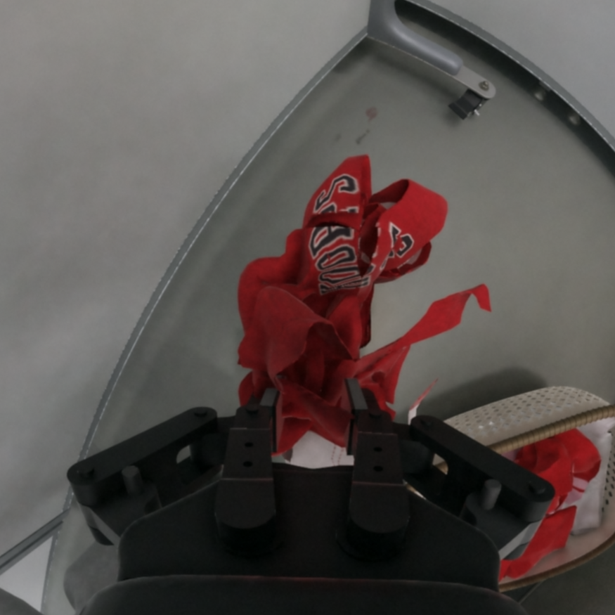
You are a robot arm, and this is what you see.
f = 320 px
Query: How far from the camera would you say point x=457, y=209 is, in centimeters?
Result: 38.6 centimeters
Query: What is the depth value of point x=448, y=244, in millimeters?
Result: 388 millimeters
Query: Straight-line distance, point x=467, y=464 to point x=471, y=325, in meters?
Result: 0.356 meters
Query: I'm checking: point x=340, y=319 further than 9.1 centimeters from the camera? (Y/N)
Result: Y
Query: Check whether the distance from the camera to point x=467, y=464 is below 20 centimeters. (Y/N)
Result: Y
